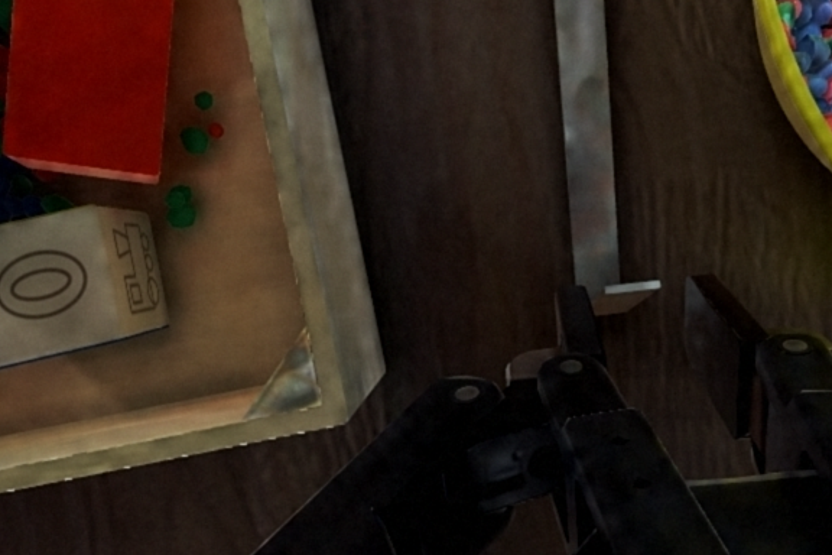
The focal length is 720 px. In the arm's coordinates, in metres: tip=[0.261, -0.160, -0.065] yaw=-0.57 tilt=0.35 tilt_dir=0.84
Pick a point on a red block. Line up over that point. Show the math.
Red block: at (113, 68)
Going straight down, the gripper lands at: (614, 312)
Gap right in the image ≈ -0.110 m
Gap up in the image ≈ 0.064 m
Image right, in the arm's axes = (cos(yaw), sin(yaw)) = (cos(-0.57), sin(-0.57)) = (0.842, -0.540)
Image up, in the arm's axes = (-sin(yaw), cos(yaw)) = (0.540, 0.842)
Move = gap right · image right + gap up · image up = -0.110 · (0.842, -0.540) + 0.064 · (0.540, 0.842) = (-0.058, 0.113) m
New position = tip + move = (0.261, -0.160) + (-0.058, 0.113) = (0.203, -0.047) m
Length of the move = √((-0.058)² + 0.113²) = 0.127 m
Lined up before moving (within 0.02 m)? 0.127 ≥ 0.02, so no
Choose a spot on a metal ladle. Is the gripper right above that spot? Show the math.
Metal ladle: at (584, 188)
Going straight down, the gripper lands at: (614, 312)
Gap right in the image ≈ -0.006 m
Gap up in the image ≈ 0.033 m
Image right, in the arm's axes = (cos(yaw), sin(yaw)) = (cos(-0.57), sin(-0.57)) = (0.842, -0.540)
Image up, in the arm's axes = (-sin(yaw), cos(yaw)) = (0.540, 0.842)
Move = gap right · image right + gap up · image up = -0.006 · (0.842, -0.540) + 0.033 · (0.540, 0.842) = (0.013, 0.031) m
New position = tip + move = (0.261, -0.160) + (0.013, 0.031) = (0.274, -0.129) m
Length of the move = √(0.013² + 0.031²) = 0.034 m
Lined up (within 0.02 m)? 0.034 ≥ 0.02, so no
